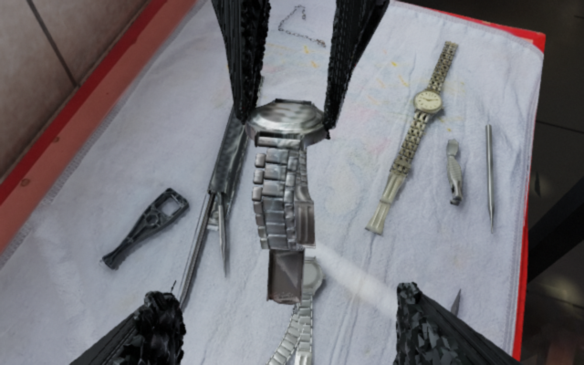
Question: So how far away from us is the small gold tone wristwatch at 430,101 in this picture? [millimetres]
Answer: 427 mm.

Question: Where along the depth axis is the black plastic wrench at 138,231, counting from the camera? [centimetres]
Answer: 35.3 cm.

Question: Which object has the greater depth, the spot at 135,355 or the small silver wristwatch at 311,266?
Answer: The small silver wristwatch at 311,266.

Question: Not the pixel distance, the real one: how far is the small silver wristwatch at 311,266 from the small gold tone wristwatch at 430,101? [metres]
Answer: 0.200 m.

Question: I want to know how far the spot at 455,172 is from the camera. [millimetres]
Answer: 386 mm.

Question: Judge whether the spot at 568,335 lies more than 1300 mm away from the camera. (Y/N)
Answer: N.

